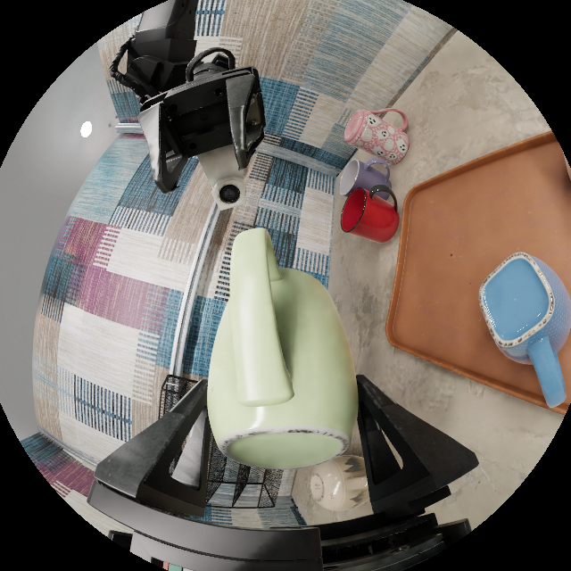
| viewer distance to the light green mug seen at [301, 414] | 6.0cm |
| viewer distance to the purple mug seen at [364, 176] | 35.2cm |
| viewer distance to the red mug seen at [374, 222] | 32.7cm |
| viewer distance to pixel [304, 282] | 12.9cm |
